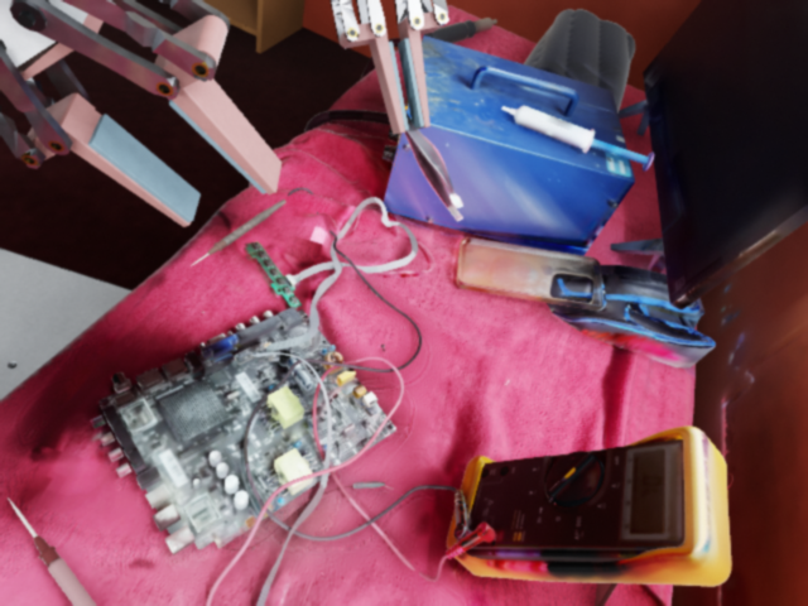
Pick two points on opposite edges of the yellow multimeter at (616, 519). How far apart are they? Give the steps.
Actual size: about 18.5 cm
Edge pixels: (447, 544), (728, 503)
Size in the image = sqrt((728 - 447)^2 + (544 - 503)^2) = 284 px
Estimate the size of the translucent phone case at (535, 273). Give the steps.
Actual size: about 16.6 cm
Edge pixels: (458, 261), (603, 285)
Size in the image = sqrt((603 - 458)^2 + (285 - 261)^2) = 147 px
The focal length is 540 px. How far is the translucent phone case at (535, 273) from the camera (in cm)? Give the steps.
Distance from the camera = focal length * actual size / size in the image = 540 * 16.6 / 147 = 61.0 cm
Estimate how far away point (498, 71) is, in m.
0.575
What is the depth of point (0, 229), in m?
1.384
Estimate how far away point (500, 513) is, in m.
0.388
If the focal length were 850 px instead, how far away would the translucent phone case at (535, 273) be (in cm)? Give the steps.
Distance from the camera = focal length * actual size / size in the image = 850 * 16.6 / 147 = 96.0 cm
